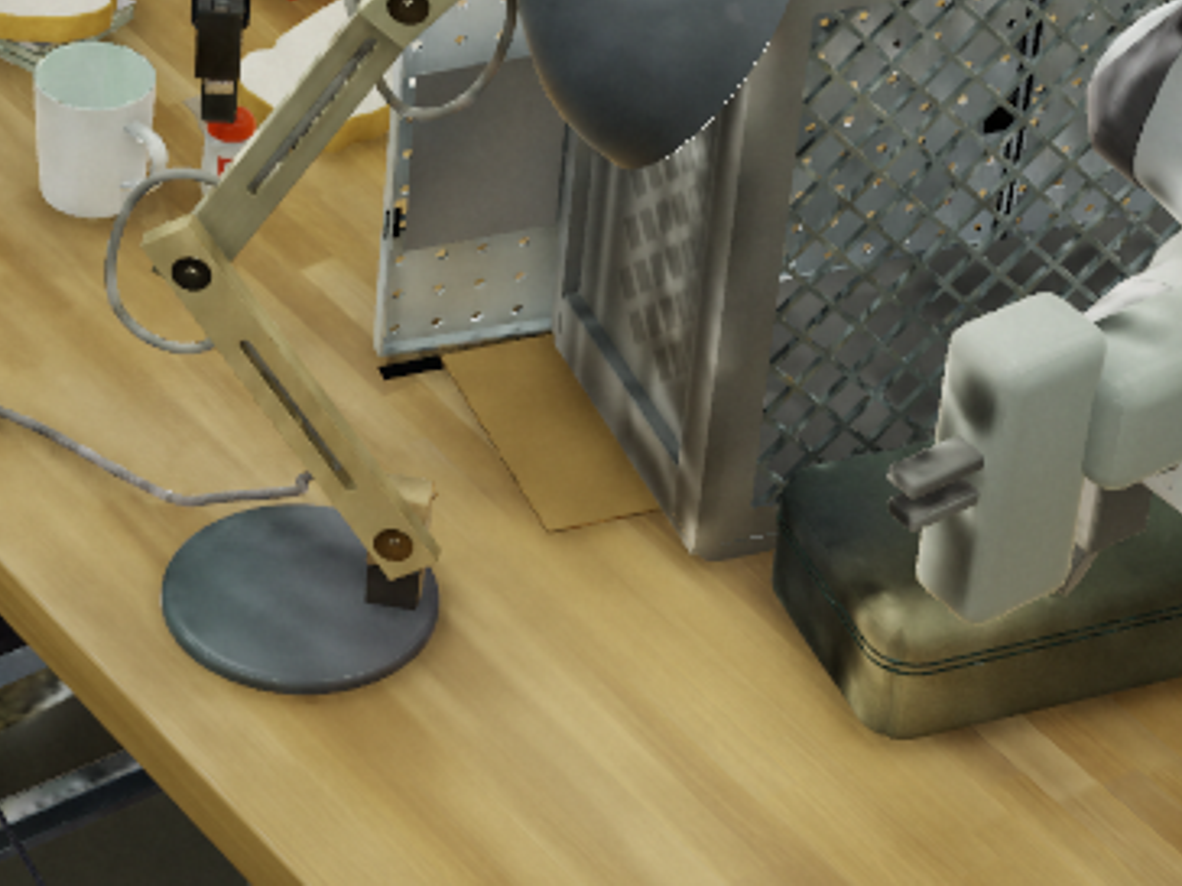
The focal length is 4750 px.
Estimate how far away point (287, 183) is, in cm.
242.5
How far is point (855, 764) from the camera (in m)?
2.514
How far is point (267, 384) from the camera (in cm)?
248.4
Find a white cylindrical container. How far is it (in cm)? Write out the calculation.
Location: (76, 150)
Endpoints: (97, 42), (105, 217)
Apparent size = sqrt((105 - 97)^2 + (217 - 42)^2) = 175 px
True size ≈ 10.6 cm
Depth = focal length * true size / apparent size = 4750 * 10.6 / 175 = 287.7 cm
